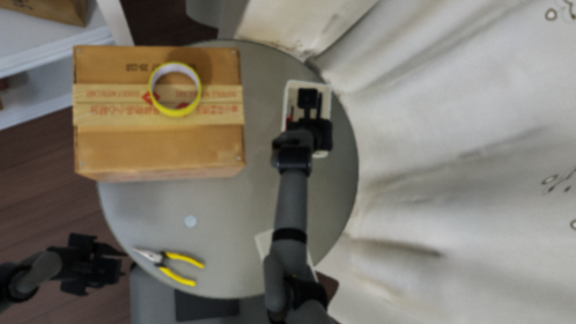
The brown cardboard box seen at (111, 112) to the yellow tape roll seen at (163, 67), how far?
11.8 cm
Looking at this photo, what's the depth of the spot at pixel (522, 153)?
64.2 cm
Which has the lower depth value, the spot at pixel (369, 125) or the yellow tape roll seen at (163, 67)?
the yellow tape roll seen at (163, 67)
